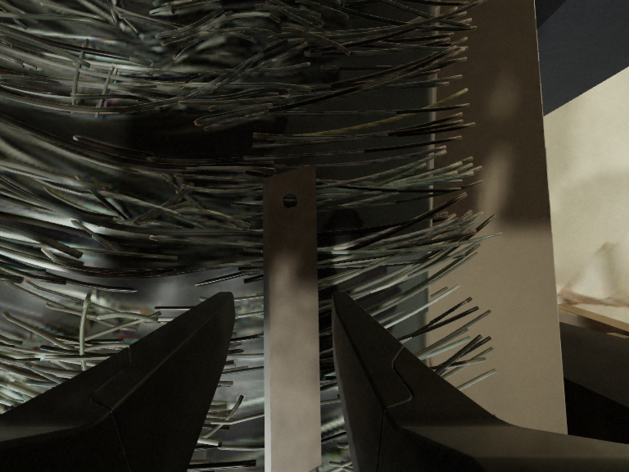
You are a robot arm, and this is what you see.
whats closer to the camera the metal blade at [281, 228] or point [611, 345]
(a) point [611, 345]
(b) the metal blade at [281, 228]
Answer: (b) the metal blade at [281, 228]
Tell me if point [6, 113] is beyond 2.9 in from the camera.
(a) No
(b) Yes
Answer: (b) Yes
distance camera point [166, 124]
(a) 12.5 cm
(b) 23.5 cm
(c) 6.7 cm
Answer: (a) 12.5 cm
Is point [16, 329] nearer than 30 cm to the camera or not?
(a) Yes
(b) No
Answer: (a) Yes
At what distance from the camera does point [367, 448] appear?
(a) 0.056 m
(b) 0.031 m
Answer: (a) 0.056 m
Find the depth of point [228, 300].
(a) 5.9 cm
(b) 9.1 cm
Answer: (b) 9.1 cm
